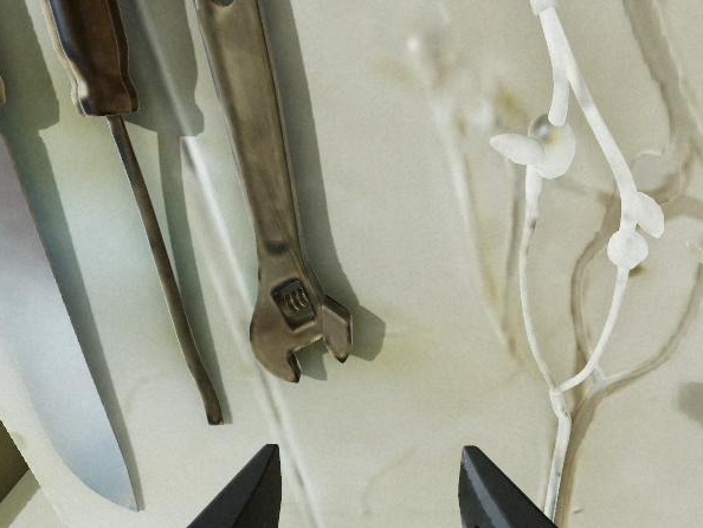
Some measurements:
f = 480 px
What distance is the adjustable wrench near x=224, y=26 from the camera at (cm)? Just the number.
16.6

What distance is the spot at pixel x=344, y=332 from the camera at (cm)? Just the number.
20.7

What distance is the spot at pixel x=466, y=465 from the camera at (cm)? Just the number.
9.7

What distance is the spot at pixel x=252, y=482 from the camera at (cm)? Just the number.
8.4

What distance is the spot at pixel x=89, y=487 from the camera at (cm)? Just the number.
26.2

What distance is the spot at pixel x=521, y=508 from the camera at (cm)? Just the number.
7.5

In the actual world, the adjustable wrench near x=224, y=26 is how far from the spot at pixel x=344, y=332 (cm)? Just the number.
12.5

